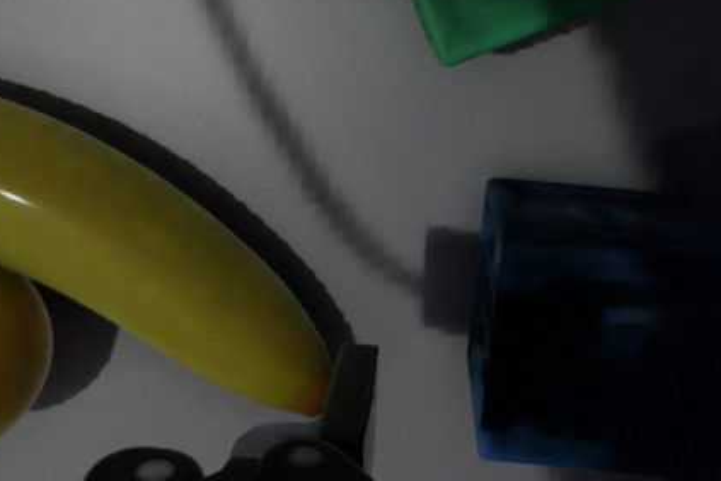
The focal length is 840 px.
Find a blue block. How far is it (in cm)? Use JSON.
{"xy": [587, 338], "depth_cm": 18.4}
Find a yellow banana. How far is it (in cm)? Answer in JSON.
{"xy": [145, 256], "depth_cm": 20.2}
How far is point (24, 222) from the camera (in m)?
0.198
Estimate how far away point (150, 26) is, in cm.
22.5
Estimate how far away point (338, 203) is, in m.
0.234
